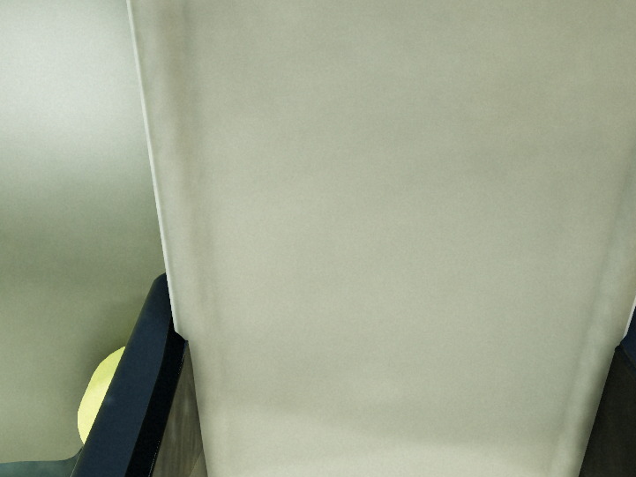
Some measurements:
Q: Let me know the depth of pixel (579, 325).
(A) 34 millimeters (B) 61 millimeters
A: B
Q: Between pixel (67, 163) and pixel (448, 413), what's closest to the camera?
(A) pixel (67, 163) (B) pixel (448, 413)
A: B
Q: Estimate the camera's range to pixel (31, 297).
(A) 123 millimeters (B) 59 millimeters
A: A
Q: Can you tell how far pixel (18, 93) is from the camera?
(A) 439 millimeters (B) 212 millimeters (C) 911 millimeters (D) 102 millimeters
A: D
